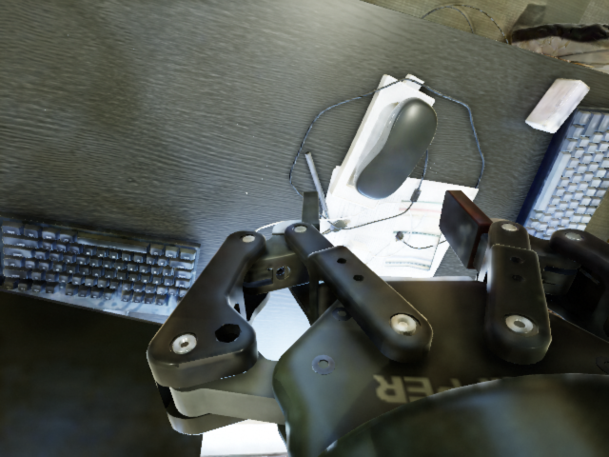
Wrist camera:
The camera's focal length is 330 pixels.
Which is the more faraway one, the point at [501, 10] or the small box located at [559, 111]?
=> The point at [501, 10]
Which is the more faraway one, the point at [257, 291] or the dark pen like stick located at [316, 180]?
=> The dark pen like stick located at [316, 180]
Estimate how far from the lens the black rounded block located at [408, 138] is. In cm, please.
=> 50.3 centimetres
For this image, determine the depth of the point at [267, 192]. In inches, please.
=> 22.6 inches
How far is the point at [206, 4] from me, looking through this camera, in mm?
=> 432 millimetres
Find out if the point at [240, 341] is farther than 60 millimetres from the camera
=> Yes
